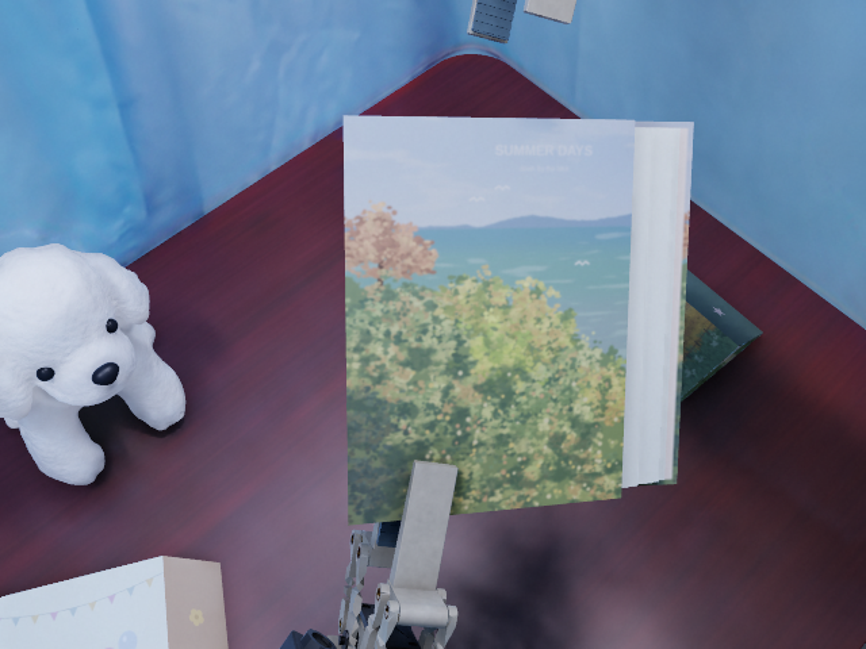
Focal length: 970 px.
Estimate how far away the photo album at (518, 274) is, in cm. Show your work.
Physical size ≈ 18.2 cm
Endpoints: (518, 117), (518, 508)
Size in pixels = 508 − 117 = 391 px
Depth = focal length × physical size ÷ size in pixels = 970 × 18.2 ÷ 391 = 45.2 cm
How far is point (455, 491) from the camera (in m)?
0.454
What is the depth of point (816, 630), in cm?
69.5
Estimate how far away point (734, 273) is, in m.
0.864
